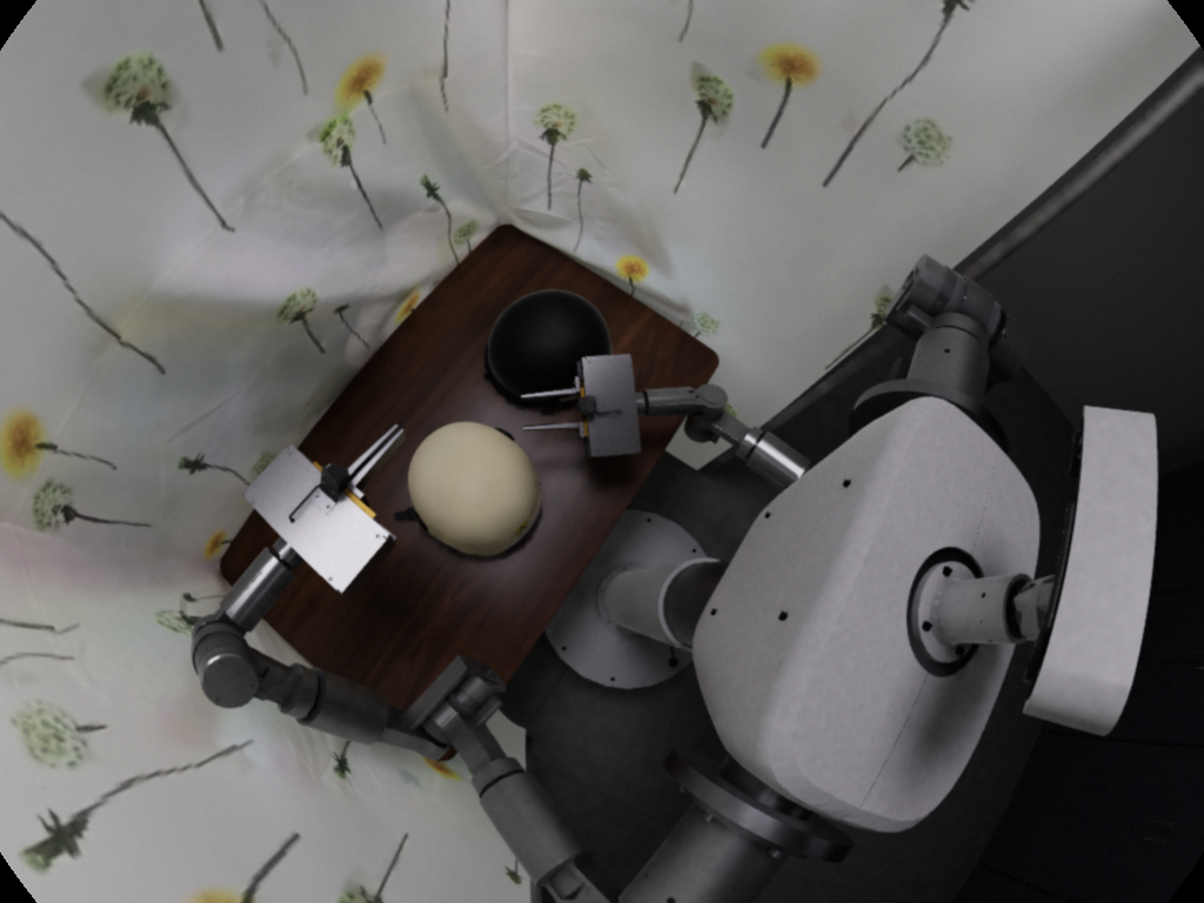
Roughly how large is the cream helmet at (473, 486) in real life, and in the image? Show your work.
Actual span ≈ 23.6 cm
Endpoints: (412, 457), (537, 516)
Apparent span = √((537 - 412)² + (516 - 457)²) = 138 px
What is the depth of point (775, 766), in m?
0.239
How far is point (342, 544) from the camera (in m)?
0.460
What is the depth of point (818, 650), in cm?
25.6
